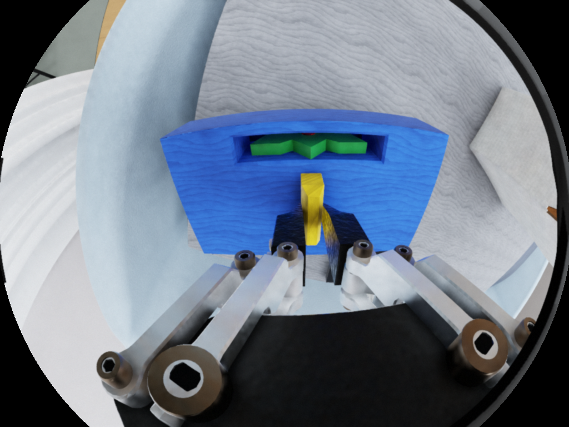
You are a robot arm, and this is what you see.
Relative to the camera, point (380, 13) sits at a depth of 4.1 inches.
Point (491, 242) lies at a distance from point (435, 288) of about 20.5 inches.
From the look of it, point (358, 301) is 2.4 inches from the camera.
Of the pair point (328, 29) and point (491, 242), the one farther out is point (491, 242).
